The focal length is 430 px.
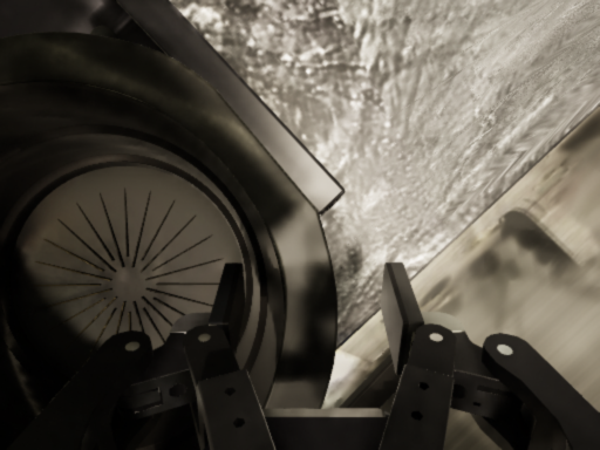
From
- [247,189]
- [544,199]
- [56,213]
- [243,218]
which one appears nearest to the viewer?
[247,189]

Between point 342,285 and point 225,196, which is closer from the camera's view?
point 225,196

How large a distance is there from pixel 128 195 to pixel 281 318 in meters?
0.11

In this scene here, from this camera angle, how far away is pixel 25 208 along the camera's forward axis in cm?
20.8

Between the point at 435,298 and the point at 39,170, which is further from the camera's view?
the point at 435,298

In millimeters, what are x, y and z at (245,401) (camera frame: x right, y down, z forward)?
(-12, 39, 95)

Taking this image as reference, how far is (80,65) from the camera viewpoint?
0.463ft

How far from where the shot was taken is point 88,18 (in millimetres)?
213

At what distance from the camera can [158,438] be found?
18.8cm

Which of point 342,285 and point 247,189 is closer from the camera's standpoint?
point 247,189

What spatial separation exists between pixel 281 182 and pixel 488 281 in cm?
105.2

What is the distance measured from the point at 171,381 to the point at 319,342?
0.05 metres

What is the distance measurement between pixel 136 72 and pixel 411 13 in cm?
15.8

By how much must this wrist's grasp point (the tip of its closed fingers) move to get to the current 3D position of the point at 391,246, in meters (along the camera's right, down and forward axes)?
(0.046, -0.008, 0.066)

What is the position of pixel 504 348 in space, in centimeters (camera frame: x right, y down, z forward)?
(5.6, 3.4, 11.7)

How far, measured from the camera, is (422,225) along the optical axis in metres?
0.24

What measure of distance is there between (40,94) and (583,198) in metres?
1.21

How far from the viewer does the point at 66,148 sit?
19.0 centimetres

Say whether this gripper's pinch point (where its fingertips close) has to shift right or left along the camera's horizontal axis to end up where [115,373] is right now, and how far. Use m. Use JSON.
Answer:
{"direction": "left", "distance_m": 0.052}

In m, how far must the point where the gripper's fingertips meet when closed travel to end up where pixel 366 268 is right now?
0.07

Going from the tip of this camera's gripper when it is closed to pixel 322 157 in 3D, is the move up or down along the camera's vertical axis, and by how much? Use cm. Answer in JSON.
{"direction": "up", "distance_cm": 5.7}

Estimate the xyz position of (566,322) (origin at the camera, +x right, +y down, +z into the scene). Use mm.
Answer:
(670, 246, 1080)

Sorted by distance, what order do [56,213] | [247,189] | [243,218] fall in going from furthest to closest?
[56,213], [243,218], [247,189]

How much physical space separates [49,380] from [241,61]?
0.621ft

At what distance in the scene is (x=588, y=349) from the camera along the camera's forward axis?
1085 millimetres

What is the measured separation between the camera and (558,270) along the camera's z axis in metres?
1.07

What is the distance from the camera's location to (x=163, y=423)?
0.650ft
